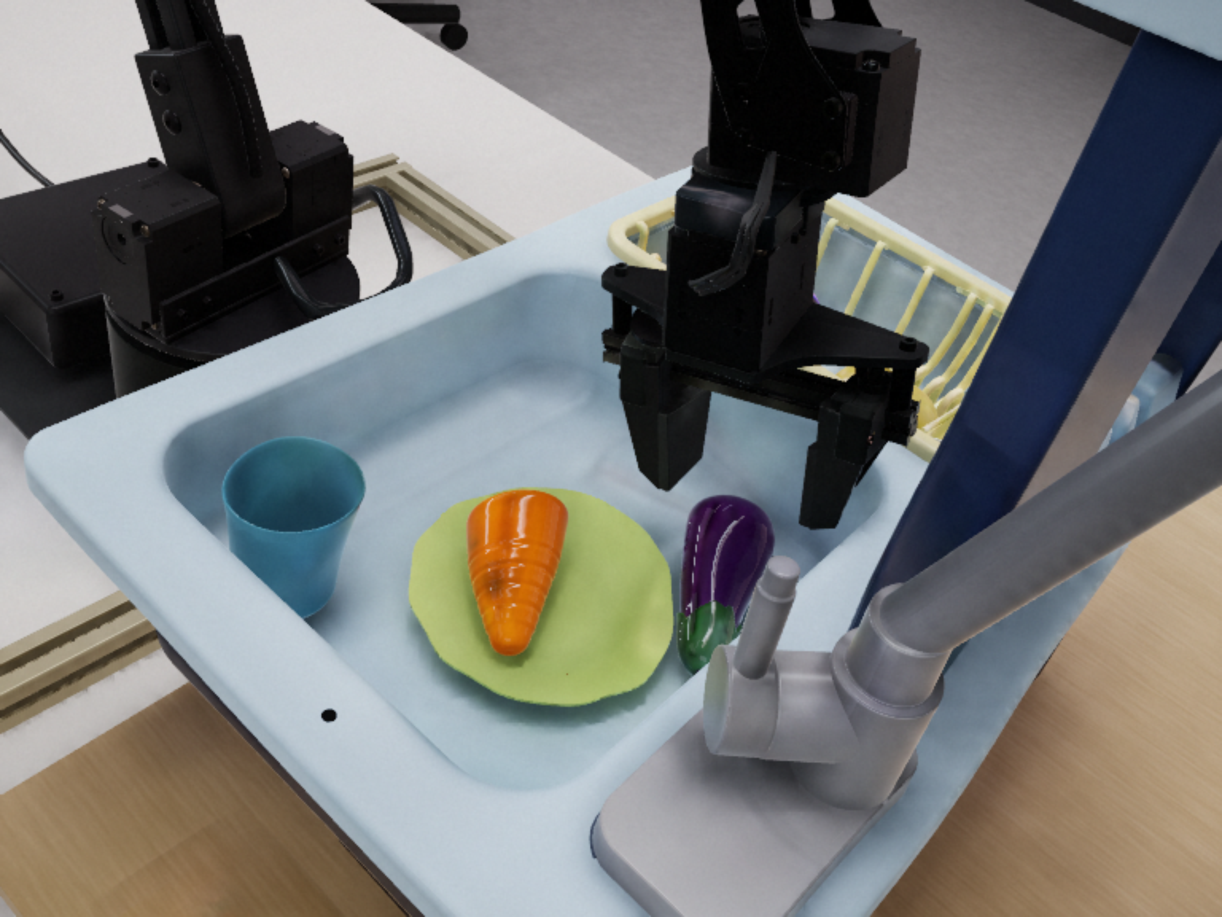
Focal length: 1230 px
Operator: If you measured the orange carrot with a tape, what would you get along its longest side (millimeters)? Just the number.
Robot: 50
Operator: Measure the width of the orange carrot from the image. [millimeters] Just the number.
Robot: 26
Operator: From the camera, how far is the orange carrot (millimeters)? Just the number.
Robot: 367
Operator: How far apart, point to point, are the yellow dish rack at 930,444 and the orange carrot at 498,542 (millimeters)? Just the number.
Robot: 141
